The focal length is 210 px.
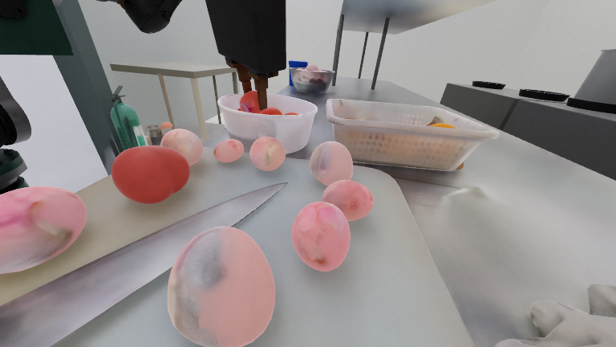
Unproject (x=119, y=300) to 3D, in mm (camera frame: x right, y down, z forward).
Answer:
(-106, 71, 117)

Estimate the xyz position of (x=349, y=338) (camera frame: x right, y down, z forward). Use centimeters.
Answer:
(2.3, 9.3, 11.7)

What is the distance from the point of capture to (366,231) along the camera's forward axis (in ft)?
0.625

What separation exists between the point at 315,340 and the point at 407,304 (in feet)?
0.215

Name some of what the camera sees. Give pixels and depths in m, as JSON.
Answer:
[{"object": "white produce basket", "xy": [386, 128], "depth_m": 0.312}, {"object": "red tomato", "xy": [160, 179], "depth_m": 0.180}]

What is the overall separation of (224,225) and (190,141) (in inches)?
4.88

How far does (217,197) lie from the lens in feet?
0.711

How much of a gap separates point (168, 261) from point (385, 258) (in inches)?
6.28

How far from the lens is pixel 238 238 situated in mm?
112

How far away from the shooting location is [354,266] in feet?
0.518

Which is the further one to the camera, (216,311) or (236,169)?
(236,169)

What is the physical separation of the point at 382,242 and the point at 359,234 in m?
0.020

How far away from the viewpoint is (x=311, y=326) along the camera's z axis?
12.0 cm

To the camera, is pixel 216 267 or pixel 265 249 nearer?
pixel 216 267

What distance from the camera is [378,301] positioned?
0.447 ft

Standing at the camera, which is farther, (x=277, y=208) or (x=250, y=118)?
(x=250, y=118)

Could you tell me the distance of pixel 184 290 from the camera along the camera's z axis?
95 millimetres

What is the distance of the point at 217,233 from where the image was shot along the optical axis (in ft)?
0.364
